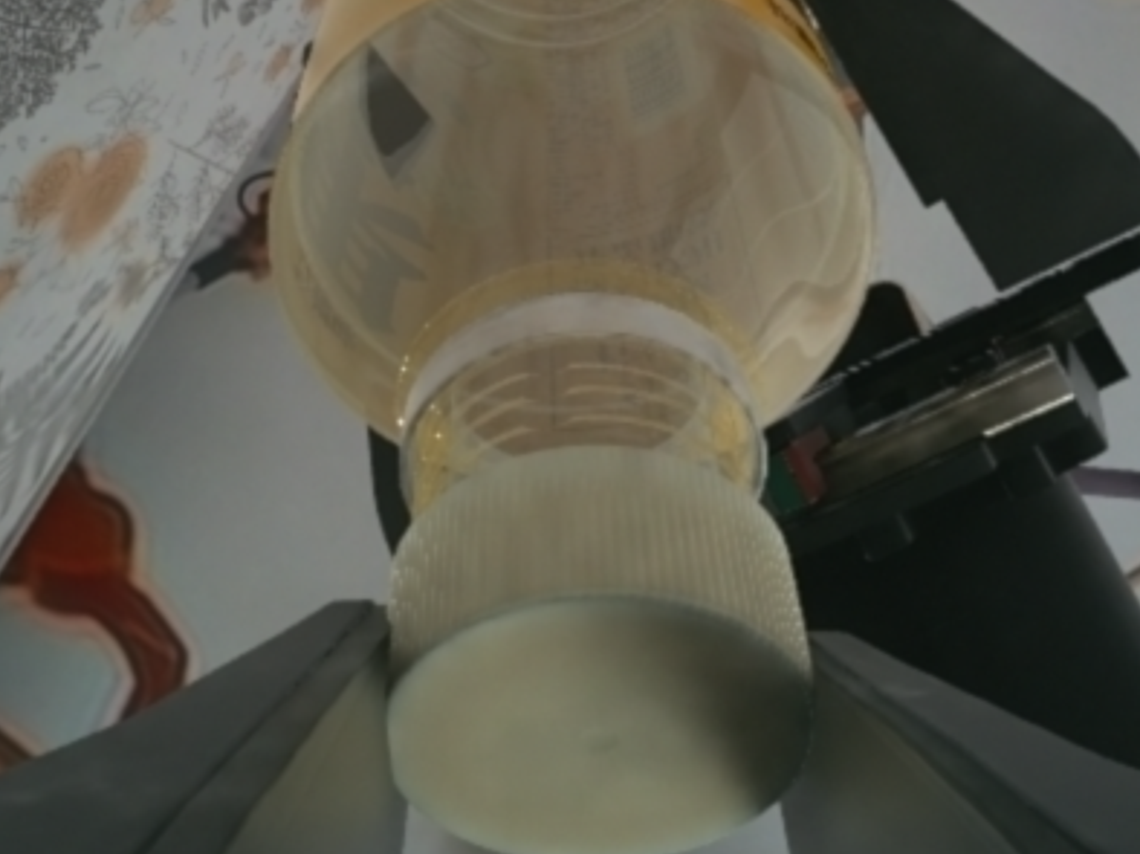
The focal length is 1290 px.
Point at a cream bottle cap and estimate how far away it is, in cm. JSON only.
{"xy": [626, 719], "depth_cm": 8.6}
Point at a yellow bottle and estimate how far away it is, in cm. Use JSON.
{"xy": [554, 108], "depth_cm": 11.2}
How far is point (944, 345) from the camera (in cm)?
20.4
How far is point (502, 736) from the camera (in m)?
0.09
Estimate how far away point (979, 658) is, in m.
0.18
